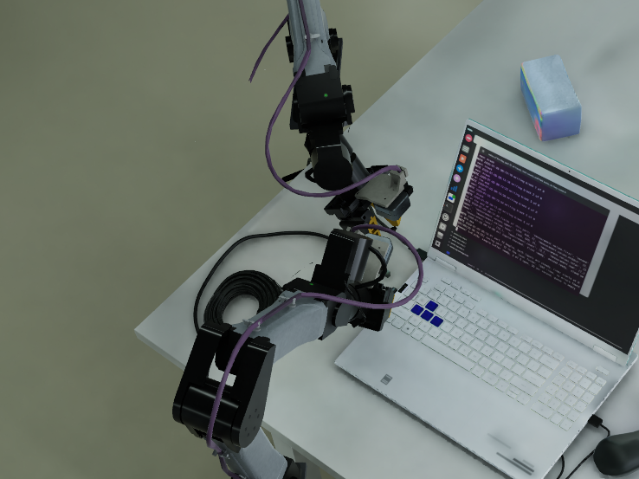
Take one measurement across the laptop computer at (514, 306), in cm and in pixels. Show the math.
Actual size ≈ 41.9 cm
Endpoints: (445, 434), (586, 175)
Size in the image = √((586 − 445)² + (434 − 175)²) = 295 px
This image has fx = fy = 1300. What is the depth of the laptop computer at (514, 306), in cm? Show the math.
Distance = focal length × actual size ÷ size in the image = 1300 × 41.9 ÷ 295 = 184.6 cm
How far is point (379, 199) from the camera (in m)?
1.916
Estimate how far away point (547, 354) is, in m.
1.917
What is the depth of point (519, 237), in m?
1.924
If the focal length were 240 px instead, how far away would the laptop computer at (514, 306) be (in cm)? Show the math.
Distance = focal length × actual size ÷ size in the image = 240 × 41.9 ÷ 295 = 34.1 cm
